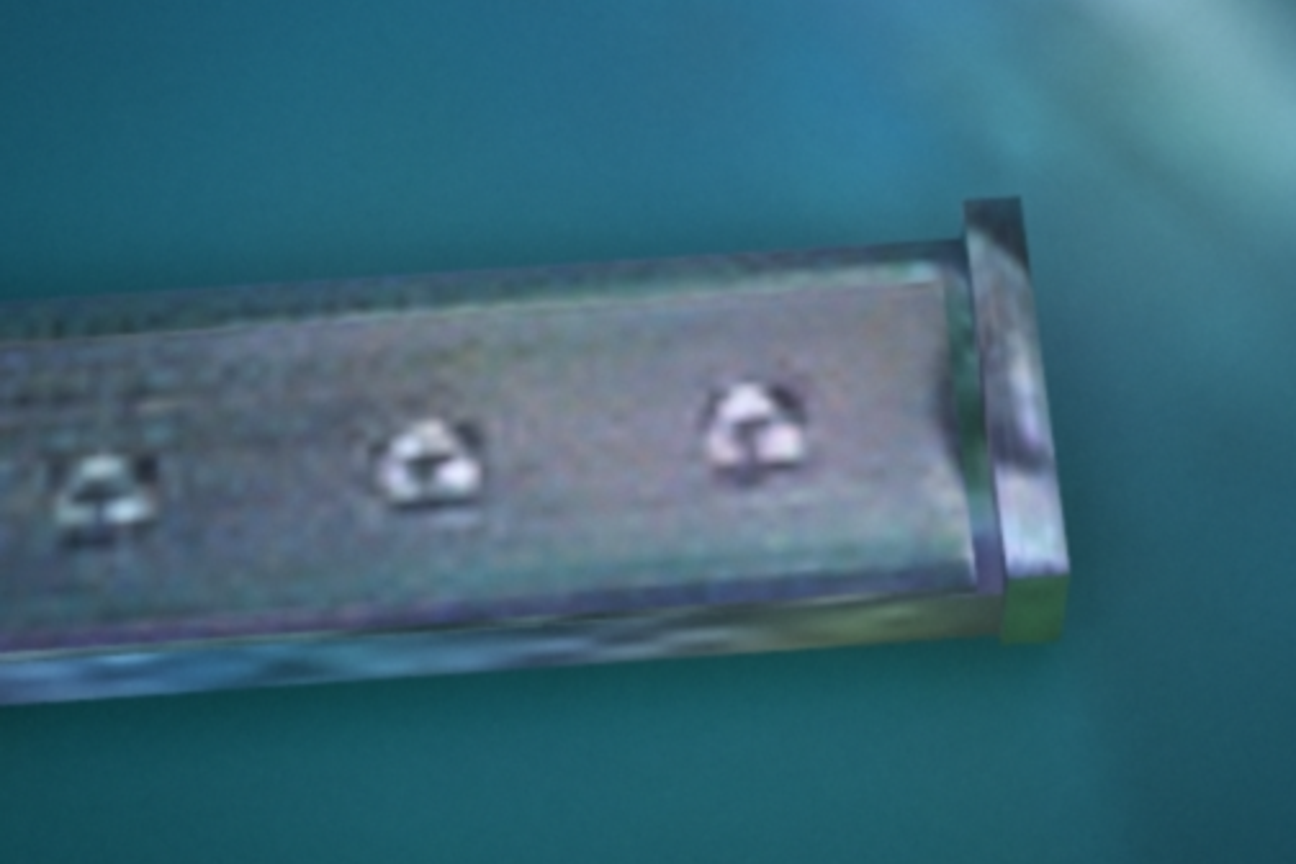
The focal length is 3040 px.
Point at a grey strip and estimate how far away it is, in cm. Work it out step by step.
Location: (124, 453)
Endpoints: (510, 267), (537, 667)
Size in pixels = sqrt((537 - 510)^2 + (667 - 267)^2) = 401 px
True size: about 3.9 cm
Depth = focal length * true size / size in pixels = 3040 * 3.9 / 401 = 29.6 cm
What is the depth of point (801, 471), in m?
0.272
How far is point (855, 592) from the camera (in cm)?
26.7
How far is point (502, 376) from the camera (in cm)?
27.7
